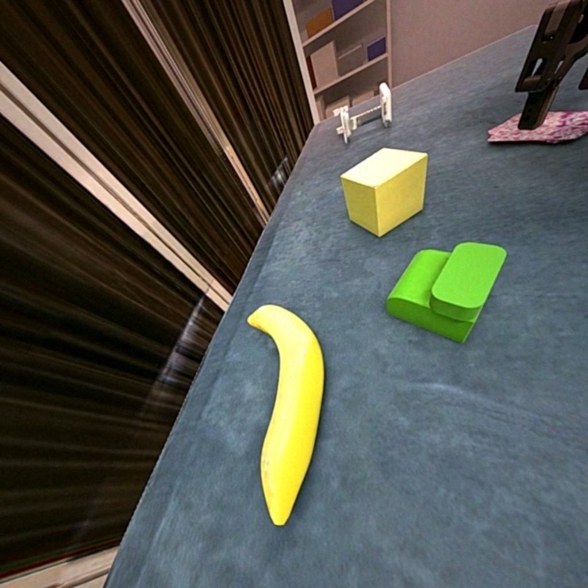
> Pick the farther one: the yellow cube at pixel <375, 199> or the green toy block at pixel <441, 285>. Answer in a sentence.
Of the pair the yellow cube at pixel <375, 199> and the green toy block at pixel <441, 285>, the one farther out is the yellow cube.
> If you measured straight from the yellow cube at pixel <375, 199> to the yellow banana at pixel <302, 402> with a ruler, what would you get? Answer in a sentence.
The real-world distance between the yellow cube at pixel <375, 199> and the yellow banana at pixel <302, 402> is approximately 0.226 m.
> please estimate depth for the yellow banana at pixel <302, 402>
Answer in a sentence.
Seen from the camera, the yellow banana at pixel <302, 402> lies at a depth of 0.151 m.
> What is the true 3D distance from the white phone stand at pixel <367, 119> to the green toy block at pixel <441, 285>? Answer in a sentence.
Measured in 3D, the distance from the white phone stand at pixel <367, 119> to the green toy block at pixel <441, 285> is 0.527 m.
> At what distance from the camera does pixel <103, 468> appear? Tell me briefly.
Pixel <103, 468> is at a depth of 0.350 m.
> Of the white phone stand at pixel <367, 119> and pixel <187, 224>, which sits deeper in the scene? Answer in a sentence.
Checking the white phone stand at pixel <367, 119> against pixel <187, 224>, the farther from the camera turns out to be pixel <187, 224>.
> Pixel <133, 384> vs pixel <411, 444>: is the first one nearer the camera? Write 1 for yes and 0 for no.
0
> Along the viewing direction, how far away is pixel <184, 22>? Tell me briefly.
Measured from the camera, pixel <184, 22> is 0.620 m away.
